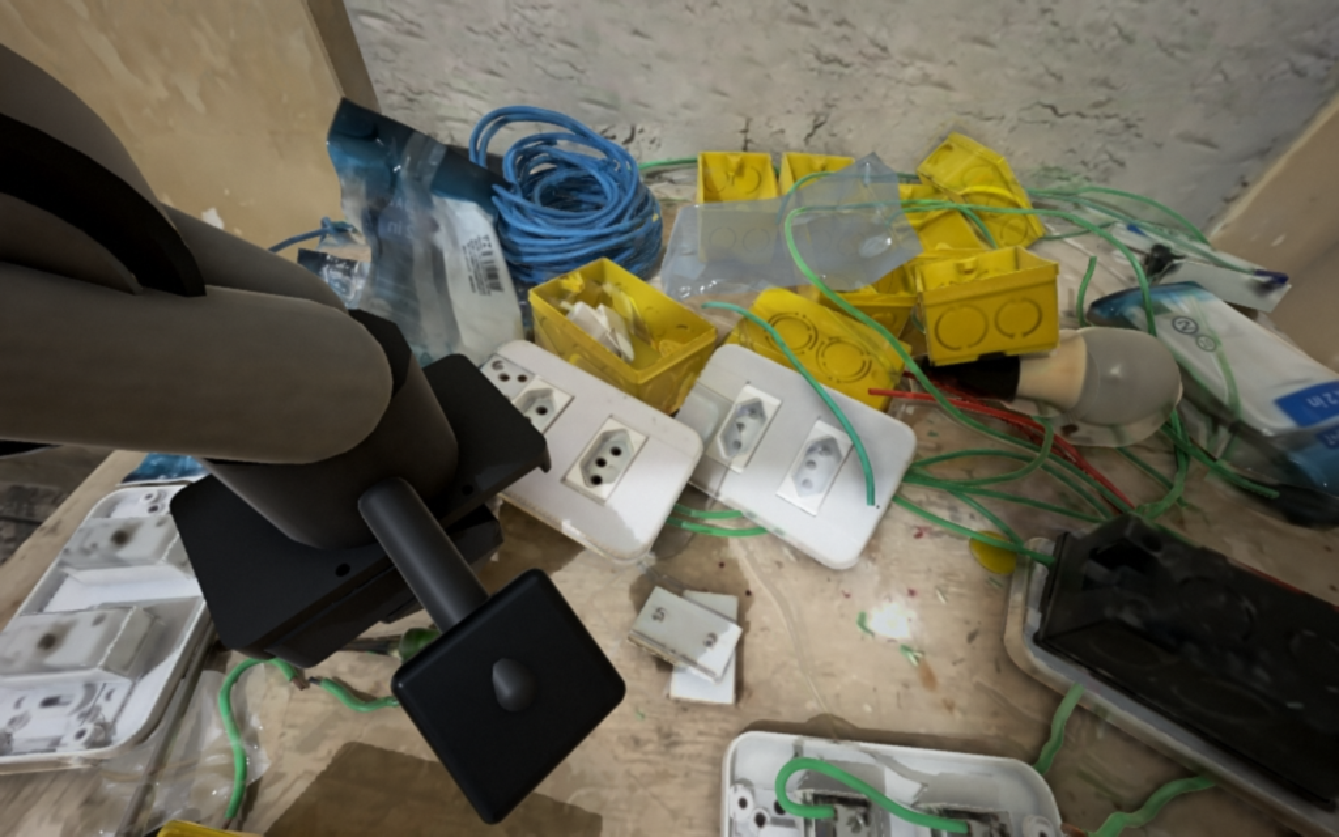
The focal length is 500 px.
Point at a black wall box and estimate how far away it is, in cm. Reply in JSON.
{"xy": [1189, 661], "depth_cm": 18.7}
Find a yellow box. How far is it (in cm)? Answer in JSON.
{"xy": [1012, 306], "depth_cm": 27.6}
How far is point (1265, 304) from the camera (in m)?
0.383
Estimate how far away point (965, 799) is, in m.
0.195
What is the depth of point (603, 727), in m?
0.211
